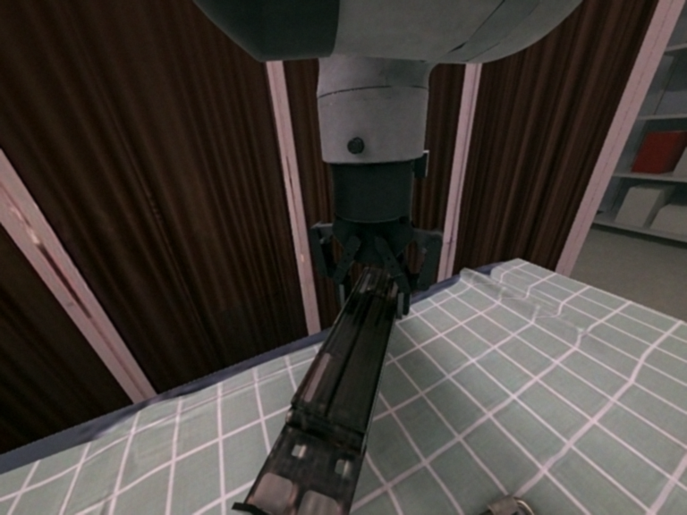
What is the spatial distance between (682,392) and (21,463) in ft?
2.084

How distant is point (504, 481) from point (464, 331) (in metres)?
0.164

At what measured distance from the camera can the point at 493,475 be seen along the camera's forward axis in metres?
0.193

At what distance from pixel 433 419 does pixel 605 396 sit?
0.576 ft

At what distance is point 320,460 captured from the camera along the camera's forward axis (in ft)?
0.517

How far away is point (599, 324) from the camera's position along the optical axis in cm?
32.4

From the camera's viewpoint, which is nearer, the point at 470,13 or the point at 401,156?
the point at 470,13

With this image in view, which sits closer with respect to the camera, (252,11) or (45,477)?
(252,11)

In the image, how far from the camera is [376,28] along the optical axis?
0.285ft

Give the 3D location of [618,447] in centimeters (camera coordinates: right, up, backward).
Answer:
(23.2, -16.0, -20.5)

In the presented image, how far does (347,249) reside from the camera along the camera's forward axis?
248 millimetres

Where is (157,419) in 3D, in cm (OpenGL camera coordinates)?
(-18.9, -16.5, -24.7)

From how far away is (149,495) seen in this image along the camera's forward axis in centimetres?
19.6

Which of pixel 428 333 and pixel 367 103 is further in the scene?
pixel 428 333

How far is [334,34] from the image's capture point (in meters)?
0.084

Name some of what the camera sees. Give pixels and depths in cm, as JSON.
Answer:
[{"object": "black folded stand", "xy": [316, 412], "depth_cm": 17.3}]

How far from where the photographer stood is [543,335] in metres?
0.315
